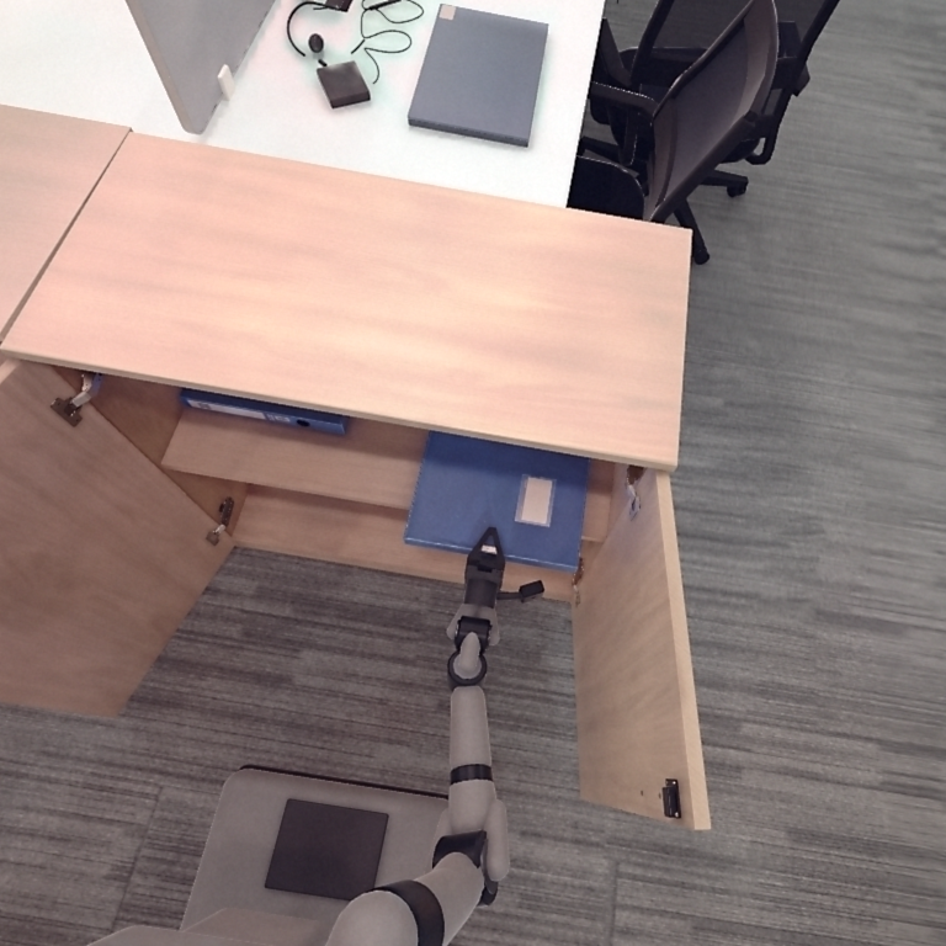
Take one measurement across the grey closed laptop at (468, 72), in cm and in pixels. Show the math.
Real size ≈ 24.1 cm
Opposite edges: (422, 64), (539, 86)
Apparent size = √((539 - 422)² + (86 - 64)²) = 119 px
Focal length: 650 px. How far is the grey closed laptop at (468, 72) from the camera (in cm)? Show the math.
Depth = focal length · real size / apparent size = 650 · 24.1 / 119 = 131.6 cm
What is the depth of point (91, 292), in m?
0.887
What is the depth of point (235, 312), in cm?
89.2
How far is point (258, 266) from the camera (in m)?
0.926
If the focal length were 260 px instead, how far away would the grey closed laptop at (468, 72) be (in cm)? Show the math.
Depth = focal length · real size / apparent size = 260 · 24.1 / 119 = 52.7 cm
